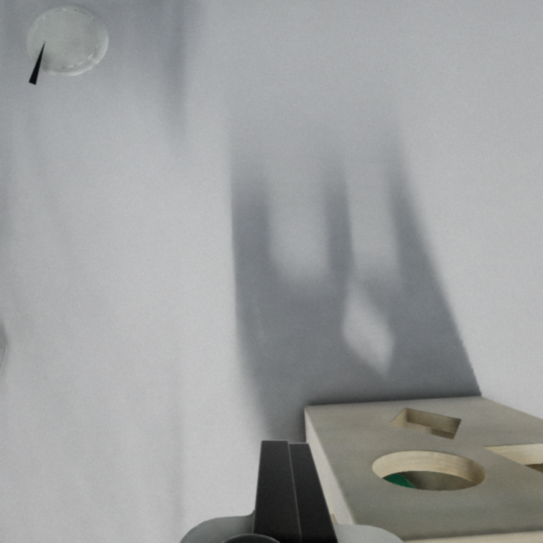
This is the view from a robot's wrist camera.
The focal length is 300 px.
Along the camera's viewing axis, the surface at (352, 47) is 277 millimetres out.
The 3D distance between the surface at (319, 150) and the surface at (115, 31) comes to 214 millimetres.
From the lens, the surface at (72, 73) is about 265 millimetres away.
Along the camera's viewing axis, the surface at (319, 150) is 263 millimetres out.
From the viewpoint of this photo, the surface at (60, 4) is 276 millimetres away.
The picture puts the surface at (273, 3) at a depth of 282 millimetres.
